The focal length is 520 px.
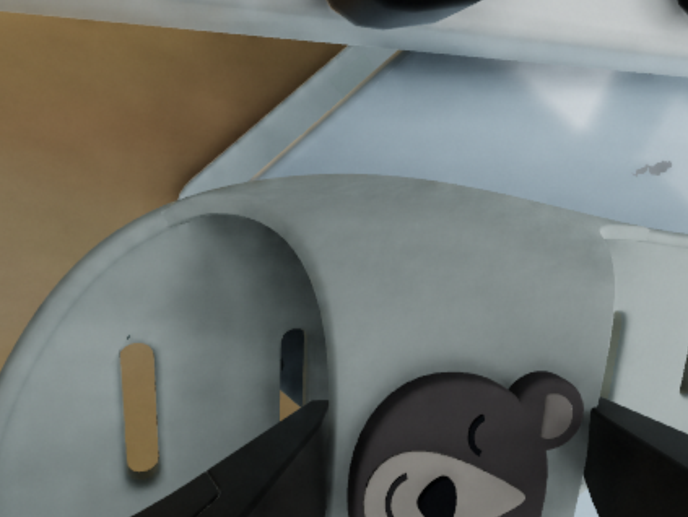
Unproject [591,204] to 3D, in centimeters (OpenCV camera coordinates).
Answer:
(8.7, -1.9, 17.2)

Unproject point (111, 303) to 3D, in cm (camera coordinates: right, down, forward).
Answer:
(-4.2, 0.8, 10.1)

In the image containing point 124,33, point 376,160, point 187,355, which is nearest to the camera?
point 187,355

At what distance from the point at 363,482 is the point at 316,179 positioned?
0.055 meters

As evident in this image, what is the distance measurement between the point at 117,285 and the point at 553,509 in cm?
9.2

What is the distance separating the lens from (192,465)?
11.5 cm

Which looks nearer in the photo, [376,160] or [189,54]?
[376,160]

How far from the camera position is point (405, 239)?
0.290 ft

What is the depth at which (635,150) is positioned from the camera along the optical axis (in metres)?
0.173

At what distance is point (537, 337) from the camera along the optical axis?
8.8cm

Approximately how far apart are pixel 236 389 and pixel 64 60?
0.208 metres

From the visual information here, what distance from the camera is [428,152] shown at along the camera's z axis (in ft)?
0.492

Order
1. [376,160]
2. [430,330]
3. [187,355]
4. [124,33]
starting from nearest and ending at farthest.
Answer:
[430,330] → [187,355] → [376,160] → [124,33]

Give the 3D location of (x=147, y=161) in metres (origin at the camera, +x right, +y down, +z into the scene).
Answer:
(-0.095, -0.047, 0.272)

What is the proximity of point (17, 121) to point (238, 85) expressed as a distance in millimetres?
98

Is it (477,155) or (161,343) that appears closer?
(161,343)

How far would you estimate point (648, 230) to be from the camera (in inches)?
5.29

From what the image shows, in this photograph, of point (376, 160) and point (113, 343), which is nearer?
point (113, 343)

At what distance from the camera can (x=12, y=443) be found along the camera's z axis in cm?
9.8

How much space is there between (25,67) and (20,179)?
4.9 cm

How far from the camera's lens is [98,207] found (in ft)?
0.886

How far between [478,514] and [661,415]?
106 mm

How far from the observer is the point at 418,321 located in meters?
0.087
